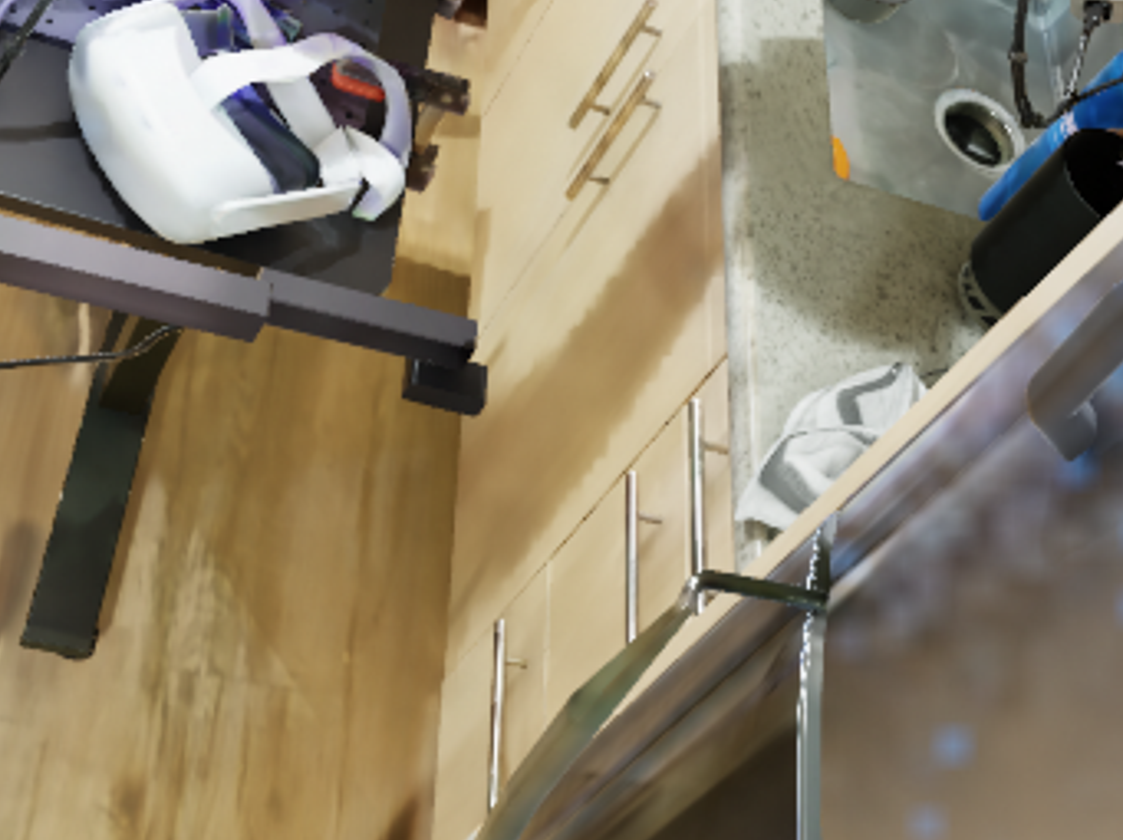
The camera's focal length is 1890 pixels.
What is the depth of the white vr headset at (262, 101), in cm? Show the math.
Physical span ≈ 24.3 cm
Endpoints: (79, 126), (404, 83)
Span in the image = √((404 − 79)² + (126 − 83)²) = 328 px
Distance from the camera = focal length × physical span ÷ span in the image = 1890 × 24.3 ÷ 328 = 140.0 cm
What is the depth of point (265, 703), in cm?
200.1
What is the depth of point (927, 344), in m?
1.516
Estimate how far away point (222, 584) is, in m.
2.050
